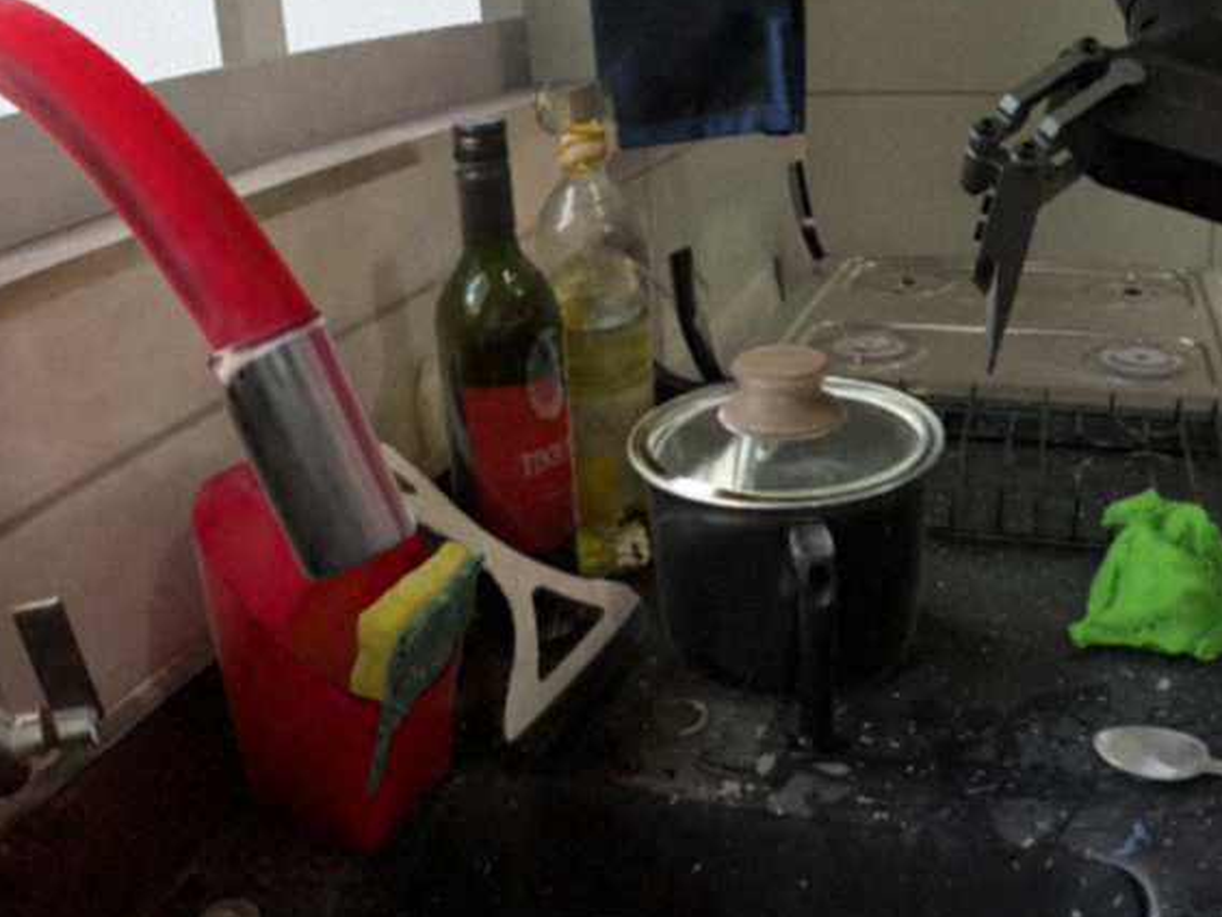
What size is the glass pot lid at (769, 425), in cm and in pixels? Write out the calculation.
Actual size ≈ 17.1 cm
Opposite edges: (637, 425), (941, 425)
Size in the image = 941 - 637 = 304 px
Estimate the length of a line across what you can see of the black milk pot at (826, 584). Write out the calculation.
Actual size ≈ 14.3 cm
Opposite edges: (663, 617), (918, 605)
Size in the image = √((918 - 663)² + (617 - 605)²) = 255 px
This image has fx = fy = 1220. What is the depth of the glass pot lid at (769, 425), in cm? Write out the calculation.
Distance from the camera = focal length × actual size / size in the image = 1220 × 17.1 / 304 = 68.6 cm
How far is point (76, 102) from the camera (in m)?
0.227
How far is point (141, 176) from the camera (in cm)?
22.4
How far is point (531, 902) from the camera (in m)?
0.602
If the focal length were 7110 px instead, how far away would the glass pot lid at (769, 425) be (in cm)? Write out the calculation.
Distance from the camera = focal length × actual size / size in the image = 7110 × 17.1 / 304 = 399.9 cm
